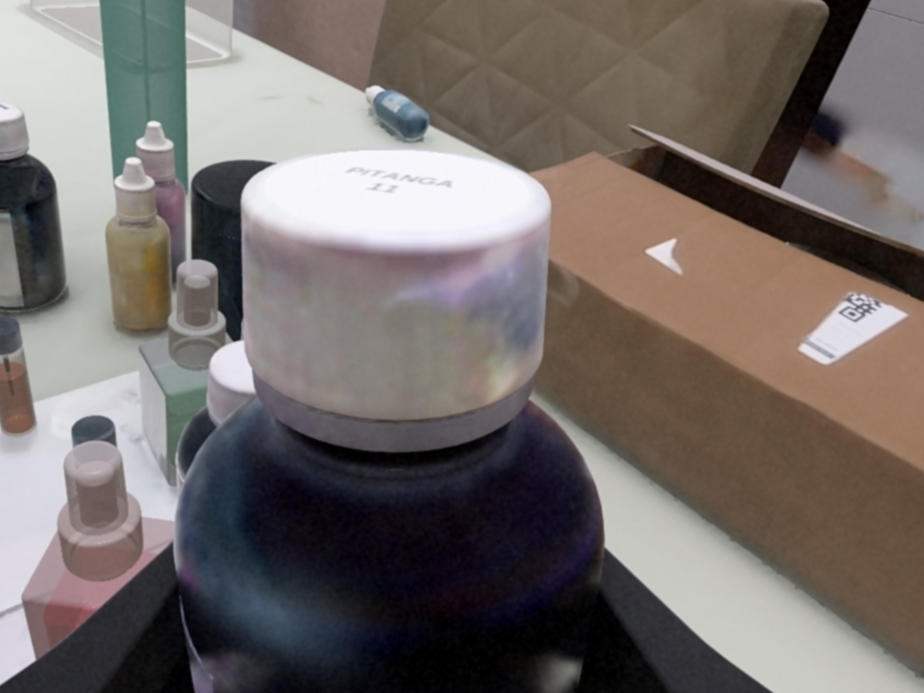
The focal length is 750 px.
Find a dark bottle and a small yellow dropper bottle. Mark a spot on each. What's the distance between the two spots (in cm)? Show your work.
Dark bottle: at (19, 262), depth ≈ 38.0 cm
Small yellow dropper bottle: at (129, 255), depth ≈ 37.1 cm
Gap in the image plane ≈ 5.9 cm
Depth gap = 38.0 - 37.1 = 0.9 cm
Straight-line distance = √(gap in the image plane² + depth gap²) = √(5.9² + 0.9²) = 6.0 cm
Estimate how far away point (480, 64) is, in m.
0.765
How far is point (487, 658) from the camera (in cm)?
6.6
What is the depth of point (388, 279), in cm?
5.7
